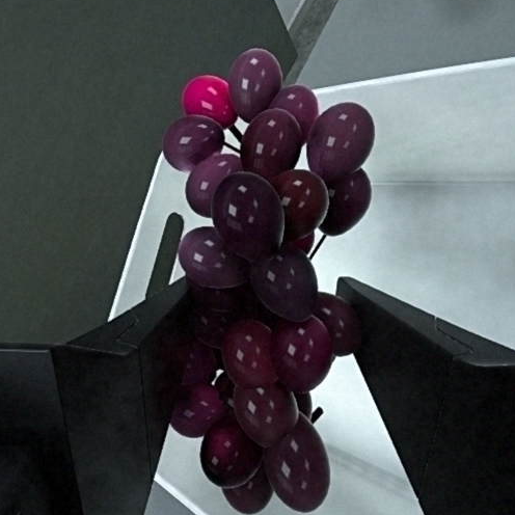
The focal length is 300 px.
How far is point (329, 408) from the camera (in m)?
0.191
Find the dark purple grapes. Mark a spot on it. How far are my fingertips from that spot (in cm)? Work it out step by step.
Where the fingertips would meet: at (262, 289), depth ≈ 10.9 cm
Dark purple grapes: at (269, 377), depth ≈ 8.3 cm
Forward = object depth - fingertip depth = 8.3 - 10.9 = -2.6 cm
Right of the fingertips ≈ -0.1 cm
Down from the fingertips ≈ 1.8 cm
Distance = sqrt(forward^2 + right^2 + down^2) = sqrt((-2.6)^2 + (-0.1)^2 + 1.8^2) = 3.2 cm
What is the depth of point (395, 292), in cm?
19.3
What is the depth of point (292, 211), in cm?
6.9
